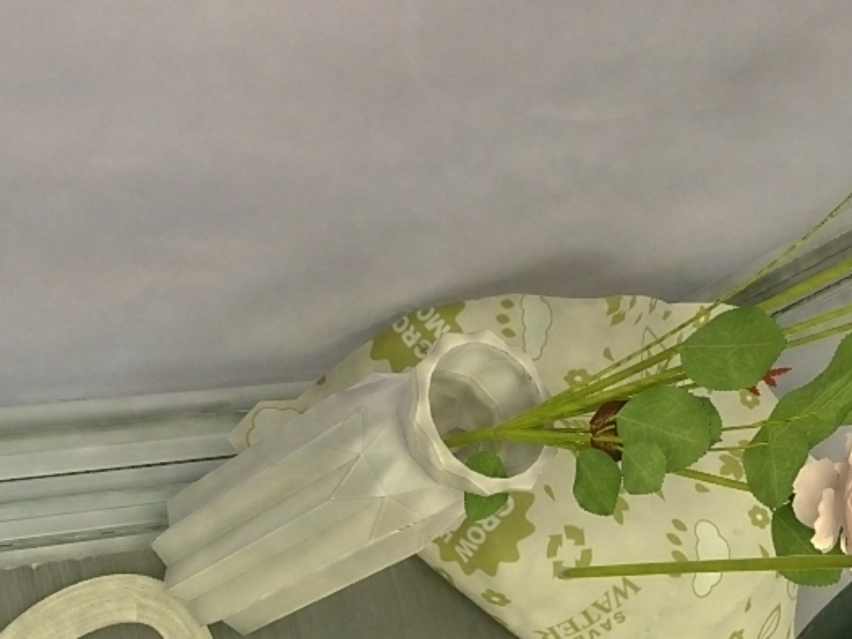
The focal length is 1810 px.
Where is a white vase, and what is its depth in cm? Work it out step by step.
Location: (361, 480)
Opposite edges: (311, 408), (397, 562)
Span in the image = √((397 - 311)² + (562 - 408)²) = 176 px
Actual span ≈ 7.8 cm
Distance from the camera = focal length × actual span / span in the image = 1810 × 7.8 / 176 = 80.2 cm
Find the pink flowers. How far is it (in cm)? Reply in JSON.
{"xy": [784, 565], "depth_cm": 55.3}
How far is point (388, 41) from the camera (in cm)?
62.1
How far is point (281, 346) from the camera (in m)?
0.977
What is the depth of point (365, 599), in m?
0.968
